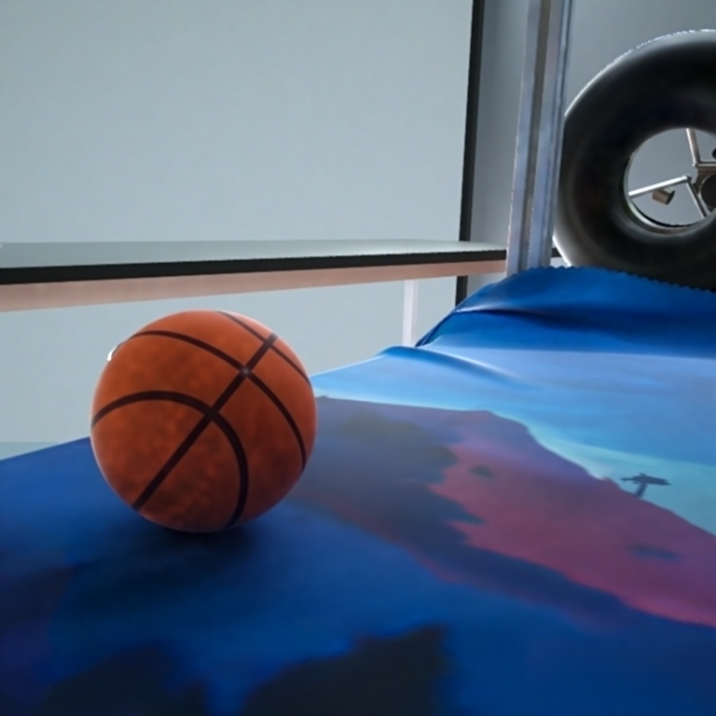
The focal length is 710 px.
1. Need to know if the spot at pixel (63,583) is further from the camera than the spot at pixel (598,496). Reply YES or NO.
NO
2. does the spot at pixel (215,584) sit further than 3.2 inches away from the lens
Reply YES or NO.
YES
3. Nearer to camera: the spot at pixel (661,194), or the orange basketball at (185,388)?
orange basketball at (185,388)
4. Give me the depth of the spot at pixel (579,339). Report lengths in inches. Number only.
20.5
